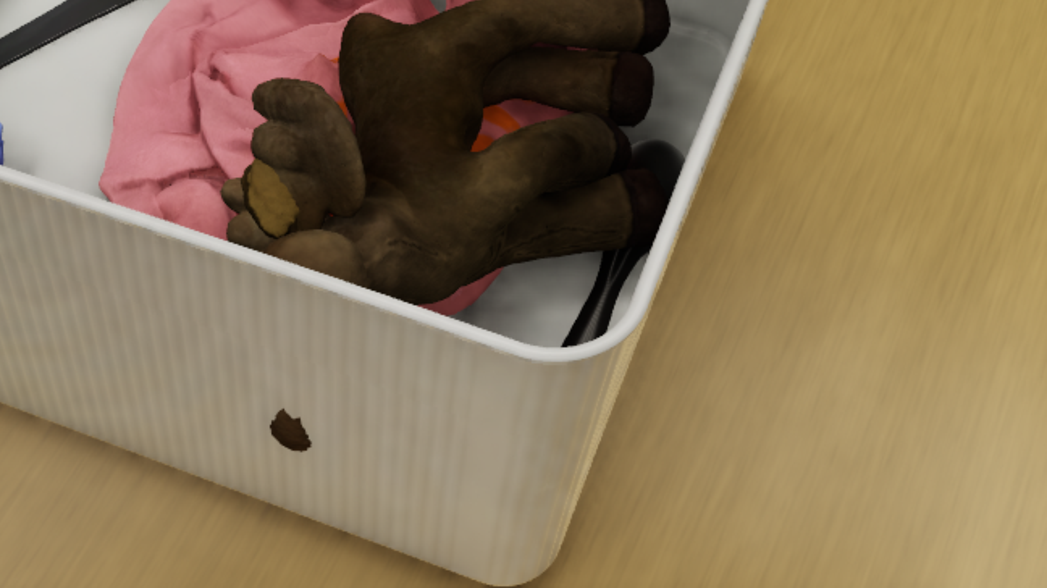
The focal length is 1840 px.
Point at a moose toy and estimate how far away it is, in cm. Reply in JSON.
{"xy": [475, 212], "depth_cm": 61.9}
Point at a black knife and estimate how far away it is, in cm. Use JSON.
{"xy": [58, 20], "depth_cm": 75.9}
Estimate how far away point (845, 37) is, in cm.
77.4
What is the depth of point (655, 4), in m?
0.697
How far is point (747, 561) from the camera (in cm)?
61.7
